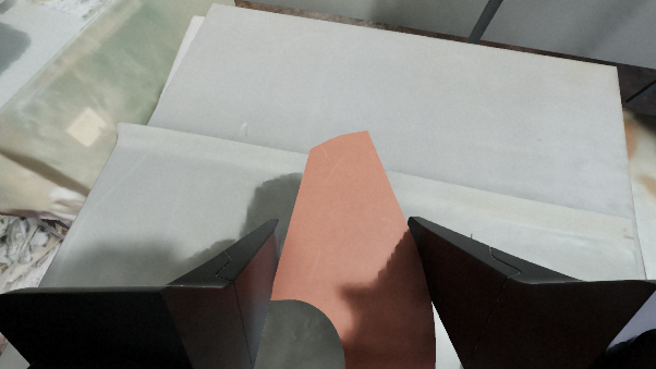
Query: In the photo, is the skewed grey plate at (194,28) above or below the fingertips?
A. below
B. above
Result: B.
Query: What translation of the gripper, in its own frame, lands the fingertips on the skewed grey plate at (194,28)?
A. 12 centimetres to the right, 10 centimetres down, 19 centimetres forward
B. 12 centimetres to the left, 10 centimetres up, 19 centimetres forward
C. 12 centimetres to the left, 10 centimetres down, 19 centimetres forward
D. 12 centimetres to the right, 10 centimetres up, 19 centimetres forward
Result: B.
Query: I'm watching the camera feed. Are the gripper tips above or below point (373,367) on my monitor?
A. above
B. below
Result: A.
